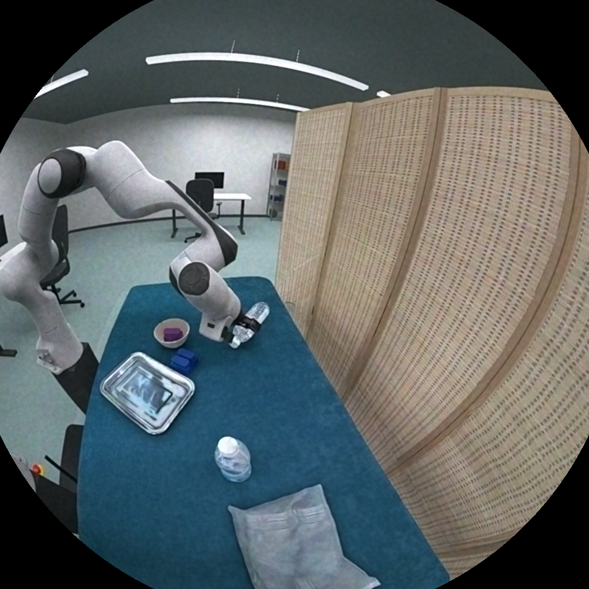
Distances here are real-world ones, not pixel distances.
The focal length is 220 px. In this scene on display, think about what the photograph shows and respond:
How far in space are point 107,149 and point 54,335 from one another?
1.814 feet

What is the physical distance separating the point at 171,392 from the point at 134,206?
460mm

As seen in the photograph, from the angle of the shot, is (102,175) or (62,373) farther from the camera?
(62,373)

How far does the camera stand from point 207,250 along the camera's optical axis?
0.469 meters

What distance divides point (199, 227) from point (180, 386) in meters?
0.413

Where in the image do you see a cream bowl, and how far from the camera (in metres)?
(160, 329), 0.644 metres

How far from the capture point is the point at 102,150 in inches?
10.02

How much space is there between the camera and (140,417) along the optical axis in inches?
15.93

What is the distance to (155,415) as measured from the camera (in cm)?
42.6

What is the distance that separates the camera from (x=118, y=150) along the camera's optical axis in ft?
0.909

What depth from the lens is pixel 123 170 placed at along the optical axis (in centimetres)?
29.5

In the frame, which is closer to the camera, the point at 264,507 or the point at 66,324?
the point at 264,507

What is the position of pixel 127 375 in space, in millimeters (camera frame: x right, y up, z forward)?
(-483, -234, 498)

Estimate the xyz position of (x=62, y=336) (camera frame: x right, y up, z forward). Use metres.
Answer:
(-0.714, -0.129, 0.420)

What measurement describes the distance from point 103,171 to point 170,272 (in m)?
0.275

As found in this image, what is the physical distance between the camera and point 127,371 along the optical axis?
509 mm

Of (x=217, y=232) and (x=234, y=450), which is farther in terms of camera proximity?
(x=217, y=232)

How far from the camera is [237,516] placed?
0.258 metres

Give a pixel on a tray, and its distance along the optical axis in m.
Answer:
[157, 407], 0.445 m
